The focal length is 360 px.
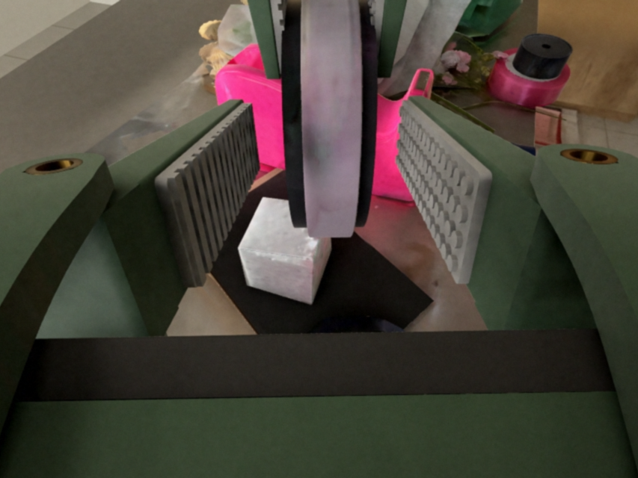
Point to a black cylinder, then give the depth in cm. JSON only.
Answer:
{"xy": [533, 57], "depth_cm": 35.7}

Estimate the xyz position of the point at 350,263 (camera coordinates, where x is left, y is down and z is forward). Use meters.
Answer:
(-0.025, 0.019, 0.275)

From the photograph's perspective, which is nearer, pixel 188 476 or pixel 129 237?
pixel 188 476

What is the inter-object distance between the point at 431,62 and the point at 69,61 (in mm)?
447

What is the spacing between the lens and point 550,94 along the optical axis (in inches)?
14.59

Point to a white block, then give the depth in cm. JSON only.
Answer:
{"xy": [269, 258], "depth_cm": 22.7}

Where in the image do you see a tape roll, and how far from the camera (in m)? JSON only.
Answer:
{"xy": [348, 60], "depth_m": 0.101}

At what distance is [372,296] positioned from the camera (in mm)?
259

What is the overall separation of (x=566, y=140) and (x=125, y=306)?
204.7 cm

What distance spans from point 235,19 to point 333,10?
0.921 ft

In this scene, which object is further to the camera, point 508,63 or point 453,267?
point 508,63

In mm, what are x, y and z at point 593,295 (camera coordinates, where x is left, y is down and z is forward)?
(-20, 4, 25)

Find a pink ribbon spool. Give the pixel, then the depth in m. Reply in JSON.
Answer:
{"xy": [525, 87], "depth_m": 0.369}

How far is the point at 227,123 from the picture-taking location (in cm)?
8.9

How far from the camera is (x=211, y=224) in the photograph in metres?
0.073

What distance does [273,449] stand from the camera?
0.018 meters

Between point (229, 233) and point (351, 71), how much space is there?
21.7 centimetres

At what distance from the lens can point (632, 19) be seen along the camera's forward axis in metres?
1.398

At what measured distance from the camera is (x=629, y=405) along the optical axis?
1.8 centimetres

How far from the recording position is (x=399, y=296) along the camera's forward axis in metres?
0.258

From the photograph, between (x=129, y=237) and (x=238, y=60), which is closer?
(x=129, y=237)
